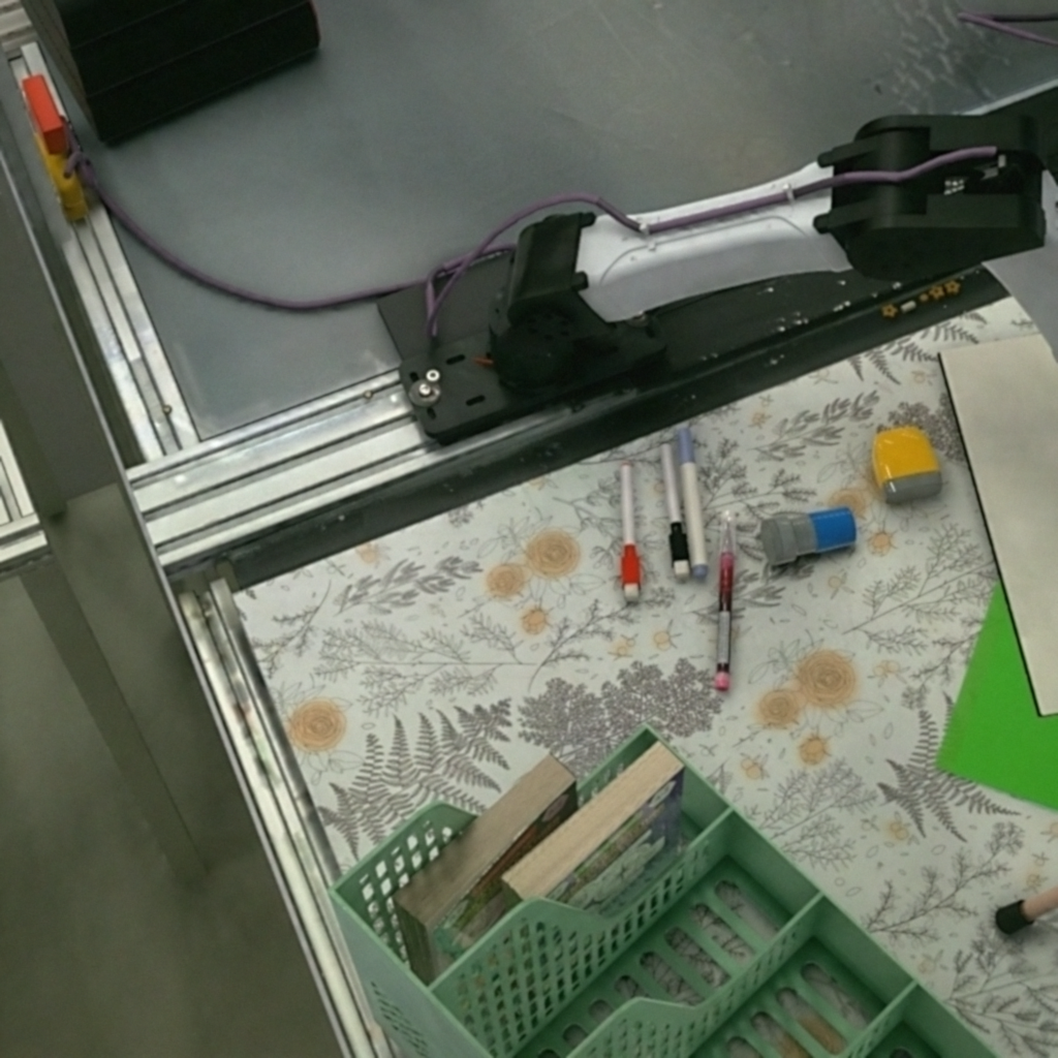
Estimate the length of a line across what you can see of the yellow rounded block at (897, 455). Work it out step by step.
Physical size ≈ 4.5 cm
Endpoints: (873, 464), (930, 445)
Size in pixels = √((930 − 873)² + (464 − 445)²) = 60 px
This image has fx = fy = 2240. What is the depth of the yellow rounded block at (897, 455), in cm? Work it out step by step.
Depth = focal length × physical size / size in pixels = 2240 × 4.5 / 60 = 168.0 cm
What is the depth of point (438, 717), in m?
1.604
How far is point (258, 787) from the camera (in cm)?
163.2
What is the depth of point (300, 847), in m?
1.622
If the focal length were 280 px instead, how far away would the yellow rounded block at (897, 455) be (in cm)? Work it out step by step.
Depth = focal length × physical size / size in pixels = 280 × 4.5 / 60 = 21.0 cm
